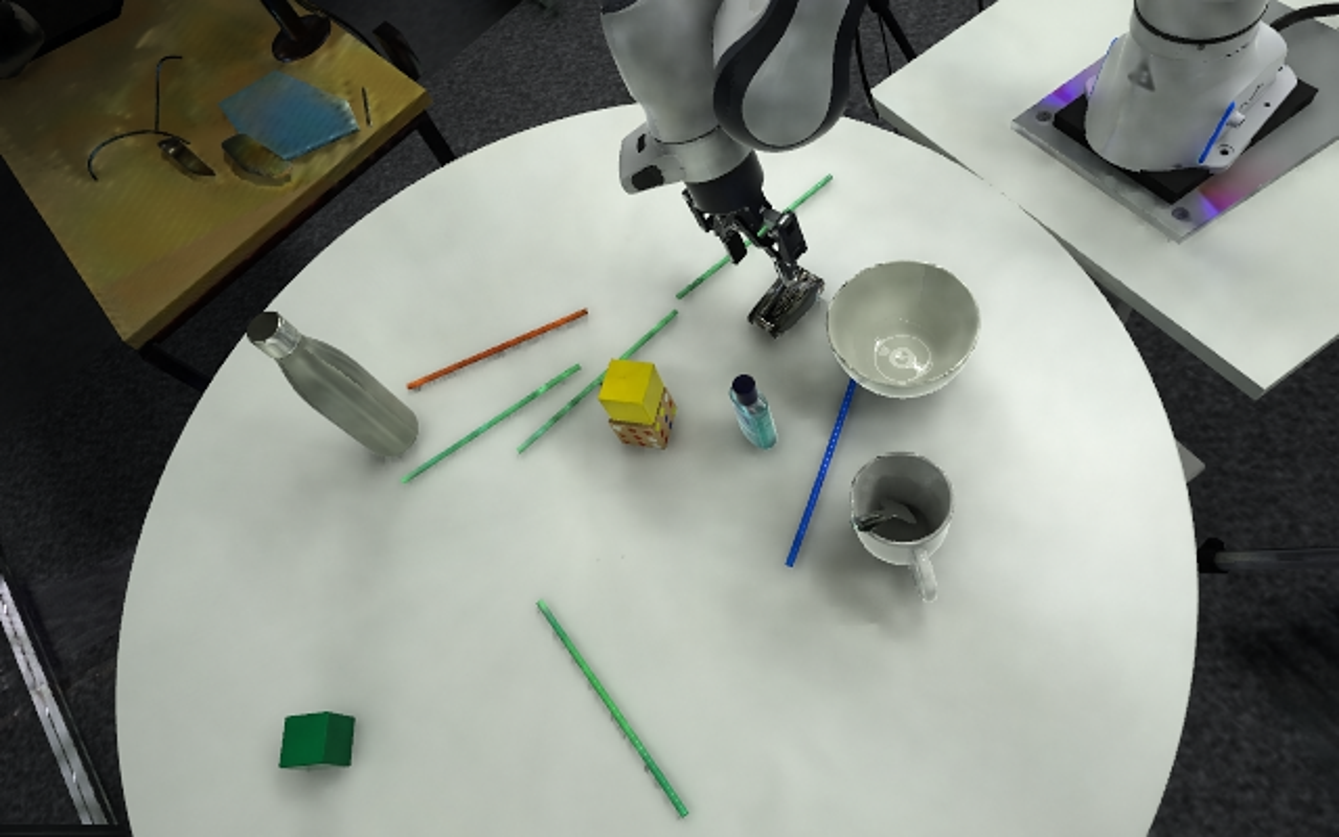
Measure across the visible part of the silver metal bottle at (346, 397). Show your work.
Actual size ≈ 6.6 cm
Edges: (328, 419), (368, 372)
Apparent size = √((368 − 328)² + (419 − 372)²) = 62 px
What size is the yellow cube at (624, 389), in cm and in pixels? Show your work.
Actual size ≈ 6.6 cm
Edges: (602, 386), (661, 395)
Apparent size = √((661 − 602)² + (395 − 386)²) = 60 px
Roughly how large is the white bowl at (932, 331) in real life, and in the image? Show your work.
Actual size ≈ 15.4 cm
Edges: (851, 378), (953, 276)
Apparent size = √((953 − 851)² + (378 − 276)²) = 144 px
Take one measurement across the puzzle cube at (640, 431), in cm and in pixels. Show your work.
Actual size ≈ 7.1 cm
Edges: (621, 443), (675, 411)
Apparent size = √((675 − 621)² + (443 − 411)²) = 63 px
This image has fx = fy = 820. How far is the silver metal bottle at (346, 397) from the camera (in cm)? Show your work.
Depth = focal length × actual size / apparent size = 820 × 6.6 / 62 = 87.3 cm
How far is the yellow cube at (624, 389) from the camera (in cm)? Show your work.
Depth = focal length × actual size / apparent size = 820 × 6.6 / 60 = 90.2 cm
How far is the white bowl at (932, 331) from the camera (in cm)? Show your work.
Depth = focal length × actual size / apparent size = 820 × 15.4 / 144 = 87.7 cm
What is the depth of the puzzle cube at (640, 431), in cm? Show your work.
Depth = focal length × actual size / apparent size = 820 × 7.1 / 63 = 92.4 cm
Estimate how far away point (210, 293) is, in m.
1.271
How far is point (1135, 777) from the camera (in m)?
0.685
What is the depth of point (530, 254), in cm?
109.8
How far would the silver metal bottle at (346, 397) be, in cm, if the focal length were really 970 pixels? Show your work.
Depth = focal length × actual size / apparent size = 970 × 6.6 / 62 = 103.3 cm
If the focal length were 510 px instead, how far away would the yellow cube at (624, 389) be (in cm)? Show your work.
Depth = focal length × actual size / apparent size = 510 × 6.6 / 60 = 56.1 cm
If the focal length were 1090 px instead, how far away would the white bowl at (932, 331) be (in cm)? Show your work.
Depth = focal length × actual size / apparent size = 1090 × 15.4 / 144 = 116.6 cm
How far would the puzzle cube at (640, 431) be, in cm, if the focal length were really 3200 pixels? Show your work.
Depth = focal length × actual size / apparent size = 3200 × 7.1 / 63 = 360.6 cm
